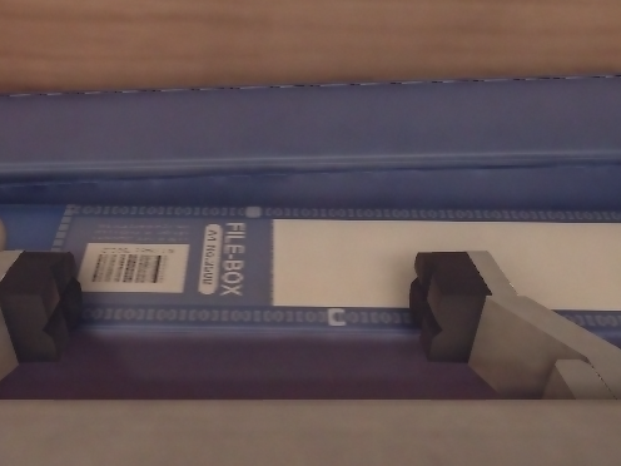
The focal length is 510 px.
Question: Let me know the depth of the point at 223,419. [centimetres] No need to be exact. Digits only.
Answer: 6

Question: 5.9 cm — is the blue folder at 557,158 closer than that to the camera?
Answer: no

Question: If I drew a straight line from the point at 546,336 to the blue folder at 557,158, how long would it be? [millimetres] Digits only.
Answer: 60

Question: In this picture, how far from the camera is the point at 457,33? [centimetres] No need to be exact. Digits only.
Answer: 15

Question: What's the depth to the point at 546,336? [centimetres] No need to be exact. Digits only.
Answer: 9

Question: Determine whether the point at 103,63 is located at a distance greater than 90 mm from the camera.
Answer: yes

